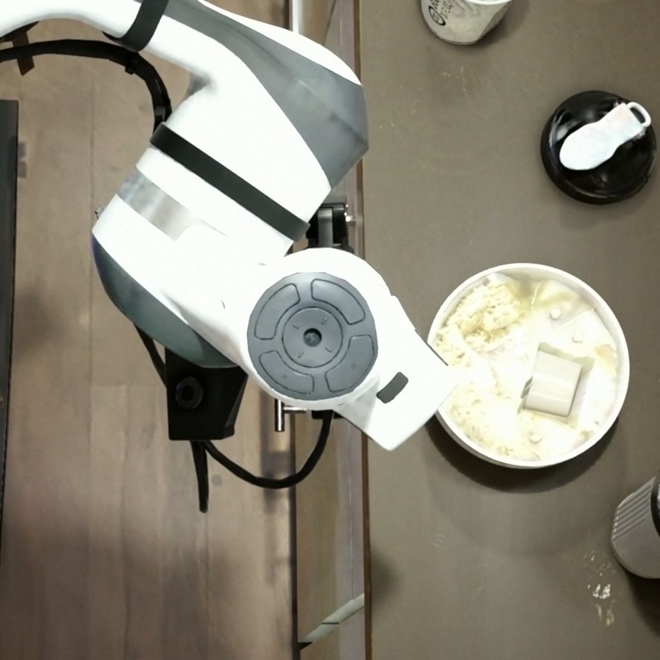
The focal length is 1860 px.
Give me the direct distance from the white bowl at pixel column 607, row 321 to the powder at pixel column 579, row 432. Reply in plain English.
Close to 0.1 m.
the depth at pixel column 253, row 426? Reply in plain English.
It's 2.5 m away.
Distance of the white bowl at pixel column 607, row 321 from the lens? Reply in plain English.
1.5 m.
